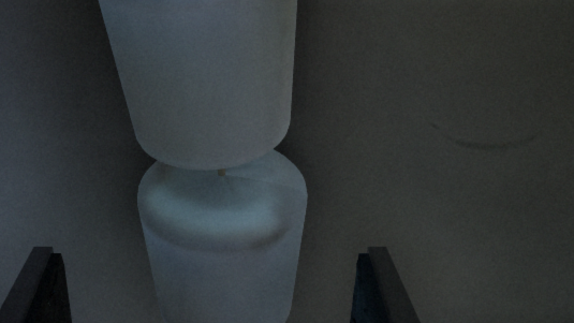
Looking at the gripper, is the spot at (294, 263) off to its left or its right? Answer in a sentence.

Compared with the jaws, the spot at (294, 263) is off to the right.

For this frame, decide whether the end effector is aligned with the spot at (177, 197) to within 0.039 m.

Yes

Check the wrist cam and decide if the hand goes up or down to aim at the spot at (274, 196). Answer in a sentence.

Per the wrist feed, pointing the jaws at the spot at (274, 196) needs a move up.

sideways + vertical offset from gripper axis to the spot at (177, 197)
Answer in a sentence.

Aligning the claw with the spot at (177, 197) in the gripper frame takes 0.007 m to the left and 0.021 m up.

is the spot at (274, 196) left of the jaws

No

